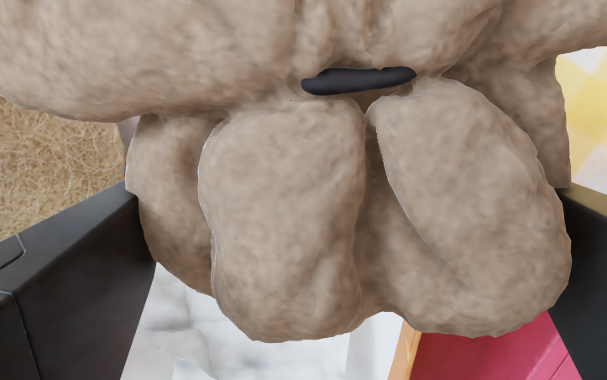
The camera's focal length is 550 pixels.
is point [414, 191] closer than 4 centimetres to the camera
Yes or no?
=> no
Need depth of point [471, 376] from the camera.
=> Roughly 25.1 centimetres.
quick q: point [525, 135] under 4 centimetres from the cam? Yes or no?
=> no
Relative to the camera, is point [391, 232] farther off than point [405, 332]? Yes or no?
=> no
